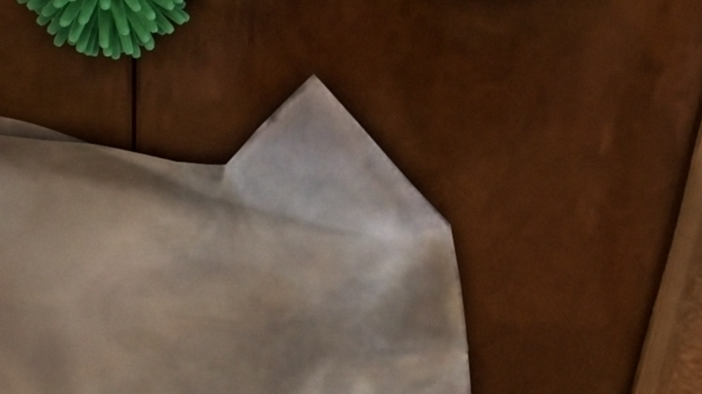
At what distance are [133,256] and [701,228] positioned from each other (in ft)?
0.477

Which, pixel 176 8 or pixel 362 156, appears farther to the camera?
pixel 362 156

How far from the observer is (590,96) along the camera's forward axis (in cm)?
23.9

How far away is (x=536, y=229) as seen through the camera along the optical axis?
0.824 ft

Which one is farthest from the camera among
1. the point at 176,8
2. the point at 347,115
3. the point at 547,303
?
the point at 547,303

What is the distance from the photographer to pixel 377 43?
23.3 centimetres

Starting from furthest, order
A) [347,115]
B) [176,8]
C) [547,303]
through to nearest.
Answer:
[547,303]
[347,115]
[176,8]

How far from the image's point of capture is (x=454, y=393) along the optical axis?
256mm

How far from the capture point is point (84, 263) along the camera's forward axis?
0.792ft

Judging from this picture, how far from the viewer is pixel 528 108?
24.0 cm

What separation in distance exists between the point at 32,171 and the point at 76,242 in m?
0.021

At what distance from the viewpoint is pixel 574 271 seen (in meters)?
0.256

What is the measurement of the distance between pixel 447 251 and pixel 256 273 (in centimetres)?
4.9

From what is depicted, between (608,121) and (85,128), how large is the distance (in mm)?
131

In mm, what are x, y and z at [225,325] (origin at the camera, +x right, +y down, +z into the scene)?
(-33, 34, 248)

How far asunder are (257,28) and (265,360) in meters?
0.086

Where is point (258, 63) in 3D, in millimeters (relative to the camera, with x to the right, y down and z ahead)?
(-22, -32, 233)

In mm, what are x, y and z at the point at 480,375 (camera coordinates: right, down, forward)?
(36, 50, 266)

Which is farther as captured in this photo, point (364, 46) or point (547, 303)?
point (547, 303)

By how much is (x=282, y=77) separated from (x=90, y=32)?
0.162ft

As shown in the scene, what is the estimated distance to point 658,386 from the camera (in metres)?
0.263

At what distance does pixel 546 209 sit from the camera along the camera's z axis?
249mm
